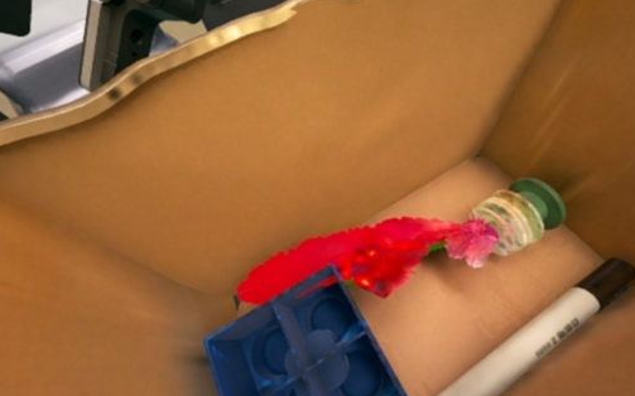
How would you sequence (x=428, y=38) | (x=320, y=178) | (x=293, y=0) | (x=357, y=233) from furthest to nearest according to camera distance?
(x=357, y=233) → (x=320, y=178) → (x=428, y=38) → (x=293, y=0)

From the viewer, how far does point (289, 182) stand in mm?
127

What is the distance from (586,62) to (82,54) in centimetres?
23.7

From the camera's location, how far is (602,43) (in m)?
0.123

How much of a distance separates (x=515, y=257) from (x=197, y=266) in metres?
0.193

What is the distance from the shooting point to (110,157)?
0.276ft

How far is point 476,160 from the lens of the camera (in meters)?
0.223

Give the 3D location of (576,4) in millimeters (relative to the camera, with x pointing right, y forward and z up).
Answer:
(127, 124, 95)

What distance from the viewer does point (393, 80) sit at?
115 millimetres

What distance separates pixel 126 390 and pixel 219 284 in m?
0.085

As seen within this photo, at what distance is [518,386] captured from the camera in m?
0.134

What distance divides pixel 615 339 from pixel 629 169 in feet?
0.287

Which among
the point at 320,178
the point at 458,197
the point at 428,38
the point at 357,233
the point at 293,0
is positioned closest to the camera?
the point at 293,0

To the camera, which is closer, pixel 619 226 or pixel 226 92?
pixel 226 92

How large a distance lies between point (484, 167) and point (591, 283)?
0.336ft

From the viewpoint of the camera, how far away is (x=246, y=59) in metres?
0.082

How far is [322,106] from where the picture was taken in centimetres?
10.6

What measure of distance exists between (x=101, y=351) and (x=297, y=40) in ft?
0.332

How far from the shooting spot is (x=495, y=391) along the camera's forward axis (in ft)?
0.449

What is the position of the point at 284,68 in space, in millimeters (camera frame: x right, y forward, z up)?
(-10, 89, 41)

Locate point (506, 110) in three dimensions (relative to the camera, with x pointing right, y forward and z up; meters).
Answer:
(0.134, 0.185, 0.062)

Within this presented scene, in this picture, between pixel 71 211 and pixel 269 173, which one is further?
pixel 269 173

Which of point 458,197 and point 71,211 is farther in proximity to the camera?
point 458,197
